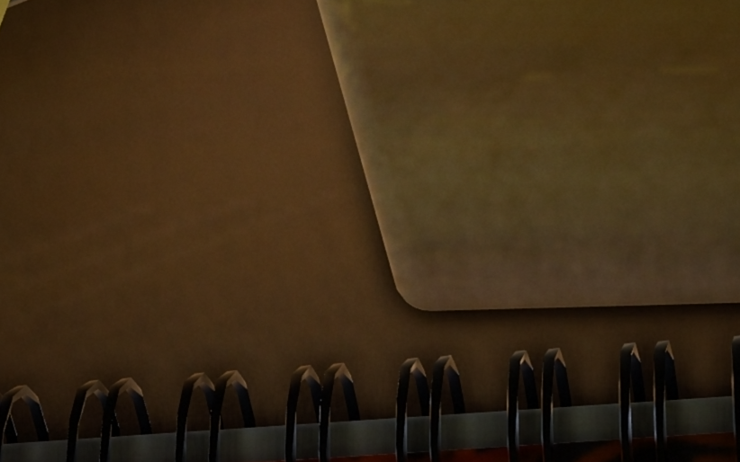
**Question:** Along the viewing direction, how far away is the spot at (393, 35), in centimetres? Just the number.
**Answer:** 25.5

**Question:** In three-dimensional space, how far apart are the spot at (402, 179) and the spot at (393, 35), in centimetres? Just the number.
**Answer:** 2.0

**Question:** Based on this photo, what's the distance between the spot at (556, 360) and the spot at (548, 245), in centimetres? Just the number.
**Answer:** 0.9

